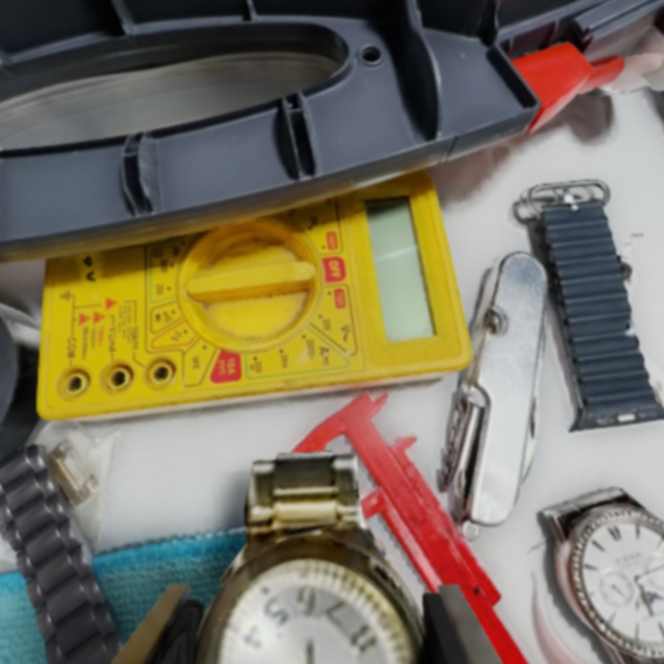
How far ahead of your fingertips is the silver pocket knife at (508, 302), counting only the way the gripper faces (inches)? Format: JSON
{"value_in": 2.2}

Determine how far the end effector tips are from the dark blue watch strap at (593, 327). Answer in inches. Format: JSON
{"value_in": 4.9}

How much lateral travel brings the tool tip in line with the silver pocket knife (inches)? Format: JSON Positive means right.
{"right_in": 2.4}

